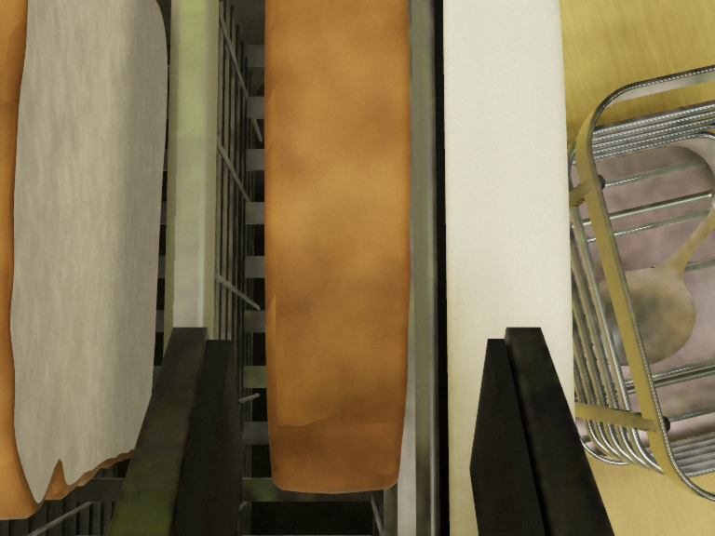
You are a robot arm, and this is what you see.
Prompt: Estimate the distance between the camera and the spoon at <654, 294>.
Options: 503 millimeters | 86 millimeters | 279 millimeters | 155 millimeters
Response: 279 millimeters

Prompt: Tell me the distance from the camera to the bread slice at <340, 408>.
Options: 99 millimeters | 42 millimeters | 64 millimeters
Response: 99 millimeters

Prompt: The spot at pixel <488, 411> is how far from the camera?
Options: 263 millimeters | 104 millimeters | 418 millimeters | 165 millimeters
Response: 104 millimeters

